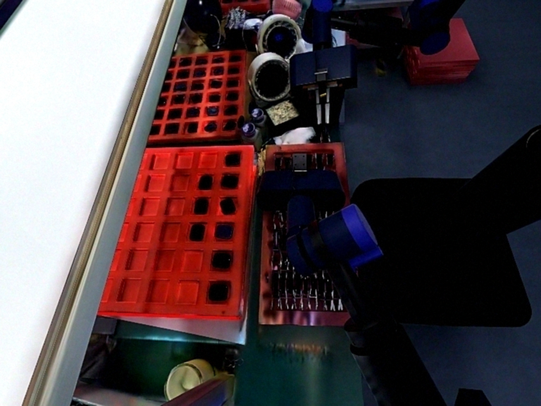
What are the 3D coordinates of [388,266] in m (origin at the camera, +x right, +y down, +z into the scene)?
(0.445, 0.238, 0.992)

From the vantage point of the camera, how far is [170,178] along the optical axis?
71.7 centimetres

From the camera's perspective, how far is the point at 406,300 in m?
0.94

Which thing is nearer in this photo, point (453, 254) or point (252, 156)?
point (252, 156)

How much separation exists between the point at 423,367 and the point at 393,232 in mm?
810

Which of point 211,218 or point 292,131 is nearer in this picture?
point 211,218

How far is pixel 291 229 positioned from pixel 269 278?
265mm

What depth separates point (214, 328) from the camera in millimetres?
661

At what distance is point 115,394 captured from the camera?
23.83 inches

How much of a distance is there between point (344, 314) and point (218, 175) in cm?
45.6

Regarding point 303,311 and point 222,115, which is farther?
point 222,115

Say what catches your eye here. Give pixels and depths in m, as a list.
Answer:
- full red cell tray (222, 118): 0.930 m

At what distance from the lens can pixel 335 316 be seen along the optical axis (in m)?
0.56

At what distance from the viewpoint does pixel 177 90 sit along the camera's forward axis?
101.5 cm

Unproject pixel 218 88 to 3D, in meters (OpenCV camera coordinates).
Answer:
(-0.196, -0.433, 0.995)

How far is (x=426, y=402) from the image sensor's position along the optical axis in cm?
28.3

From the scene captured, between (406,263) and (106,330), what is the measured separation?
987mm

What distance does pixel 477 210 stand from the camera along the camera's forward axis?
0.64m
